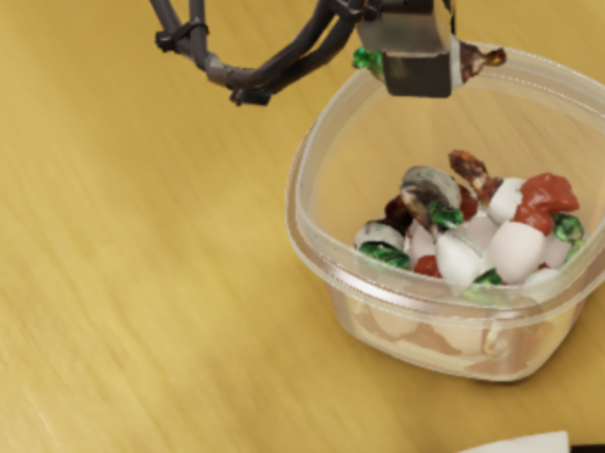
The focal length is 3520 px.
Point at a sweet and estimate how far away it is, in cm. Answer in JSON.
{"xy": [539, 195], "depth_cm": 126.4}
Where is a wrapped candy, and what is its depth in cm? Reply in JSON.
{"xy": [462, 51], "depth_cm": 118.2}
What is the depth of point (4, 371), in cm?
126.0
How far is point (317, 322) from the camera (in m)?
1.272
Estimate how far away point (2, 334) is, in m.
1.271
